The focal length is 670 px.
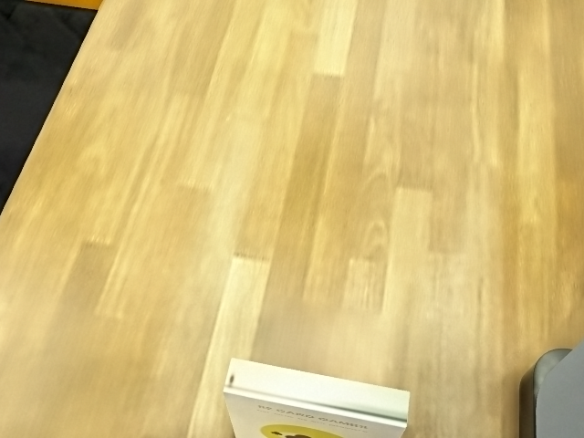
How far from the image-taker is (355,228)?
48.3cm

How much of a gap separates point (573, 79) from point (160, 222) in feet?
1.187

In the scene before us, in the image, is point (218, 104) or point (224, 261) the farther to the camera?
point (218, 104)

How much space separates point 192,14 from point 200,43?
38 millimetres

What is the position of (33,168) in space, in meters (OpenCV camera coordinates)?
(-0.197, -0.039, 0.505)

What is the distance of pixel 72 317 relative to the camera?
44.2cm

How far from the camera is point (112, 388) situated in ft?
1.371

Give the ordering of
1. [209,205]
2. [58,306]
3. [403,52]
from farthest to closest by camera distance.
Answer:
[403,52] > [209,205] > [58,306]

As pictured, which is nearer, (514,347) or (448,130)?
(514,347)

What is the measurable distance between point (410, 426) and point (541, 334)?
0.364ft

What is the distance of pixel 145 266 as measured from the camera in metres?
0.463

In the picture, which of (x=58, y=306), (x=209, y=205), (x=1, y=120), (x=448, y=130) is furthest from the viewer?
(x=1, y=120)

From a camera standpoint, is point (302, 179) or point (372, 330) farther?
point (302, 179)

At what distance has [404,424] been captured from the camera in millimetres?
311

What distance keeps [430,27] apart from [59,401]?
0.429 m

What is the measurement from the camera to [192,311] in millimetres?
446

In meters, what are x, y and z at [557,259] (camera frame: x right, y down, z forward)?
(0.187, 0.029, 0.472)

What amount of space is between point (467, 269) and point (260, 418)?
0.196 meters

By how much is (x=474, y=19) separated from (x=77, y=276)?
406mm

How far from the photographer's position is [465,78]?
1.842 feet

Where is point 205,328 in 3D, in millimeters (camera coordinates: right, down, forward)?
(-57, 73, 440)

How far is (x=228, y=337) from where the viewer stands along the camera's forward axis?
1.435 ft

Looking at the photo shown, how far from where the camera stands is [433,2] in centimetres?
61.0
